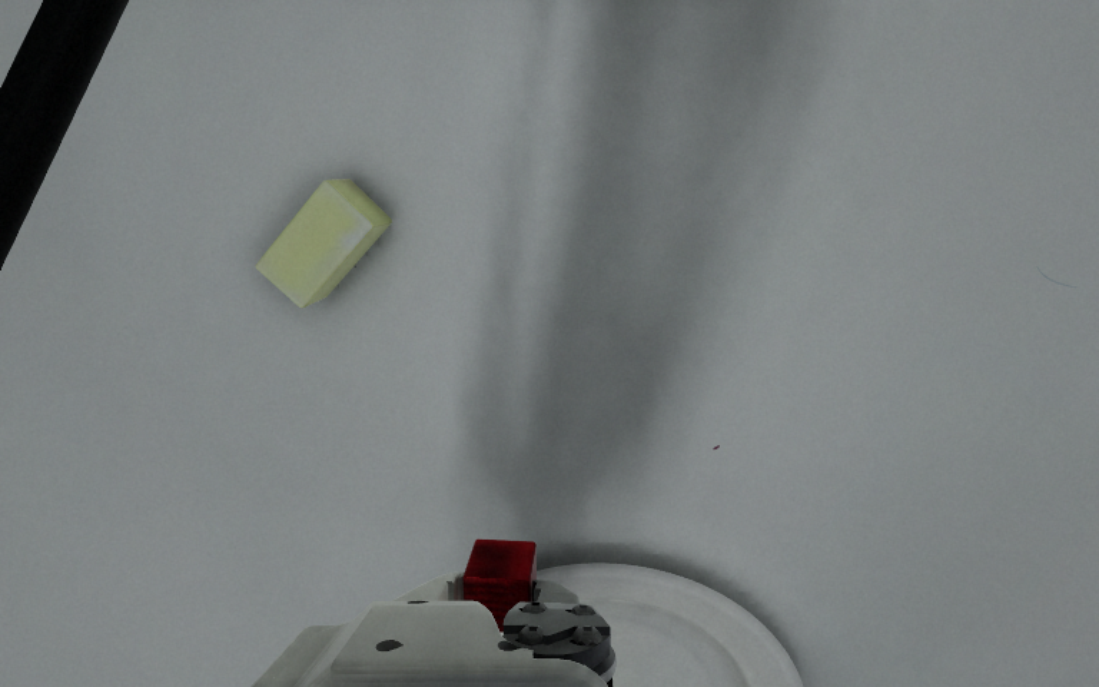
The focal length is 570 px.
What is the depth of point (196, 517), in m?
0.25
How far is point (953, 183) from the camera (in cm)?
18.2
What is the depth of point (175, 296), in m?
0.22
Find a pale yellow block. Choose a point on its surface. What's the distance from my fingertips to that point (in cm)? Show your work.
Where the fingertips would meet: at (511, 583), depth ≈ 18.6 cm
Pale yellow block: at (332, 232), depth ≈ 18.4 cm
Forward = object depth - fingertip depth = 18.4 - 18.6 = -0.2 cm
Right of the fingertips ≈ -5.8 cm
Down from the fingertips ≈ -11.5 cm
Total distance = √(forward² + right² + down²) = √((-0.2)² + (-5.8)² + (-11.5)²) = 12.9 cm
